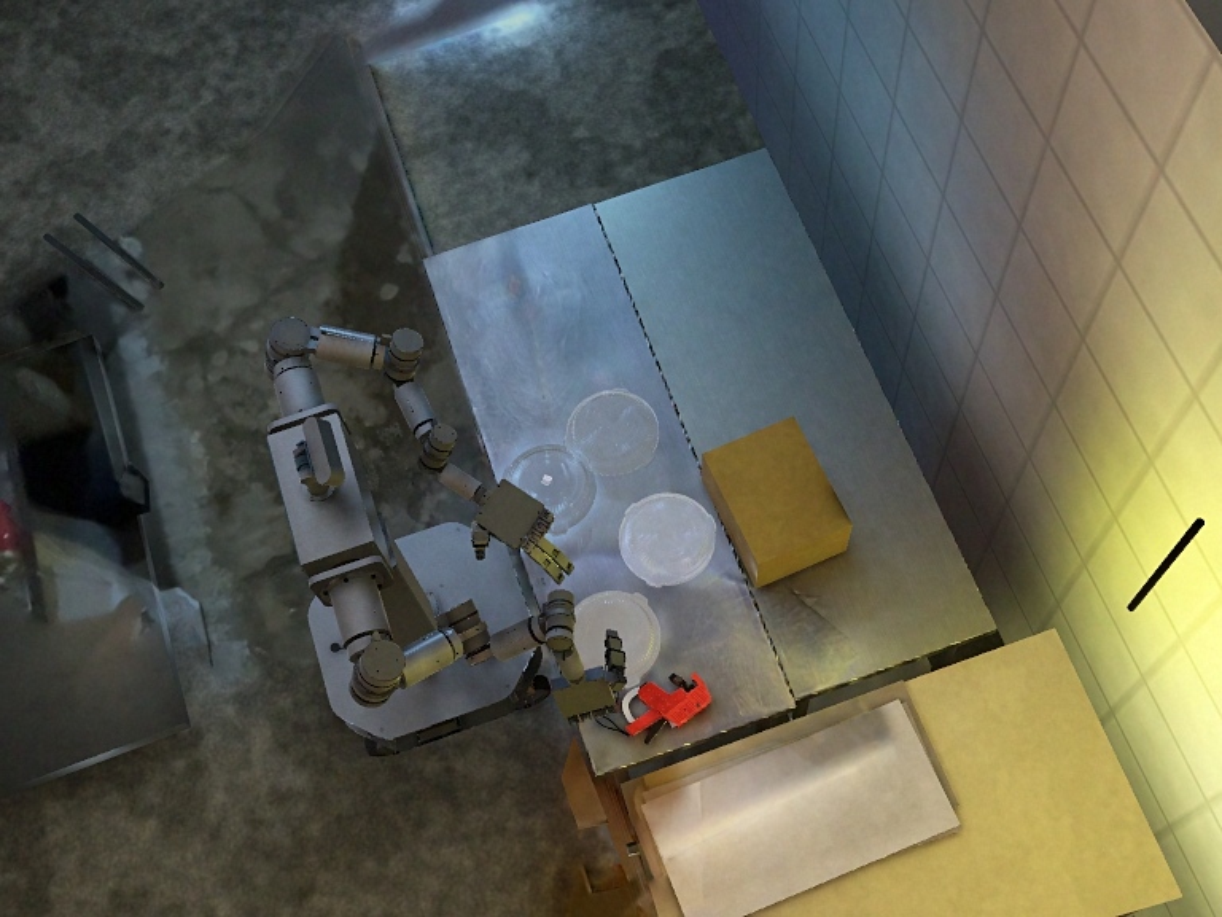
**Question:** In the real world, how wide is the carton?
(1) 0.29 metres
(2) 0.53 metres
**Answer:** 1

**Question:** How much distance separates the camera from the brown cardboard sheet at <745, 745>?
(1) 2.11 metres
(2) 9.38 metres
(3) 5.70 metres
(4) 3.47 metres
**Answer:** 4

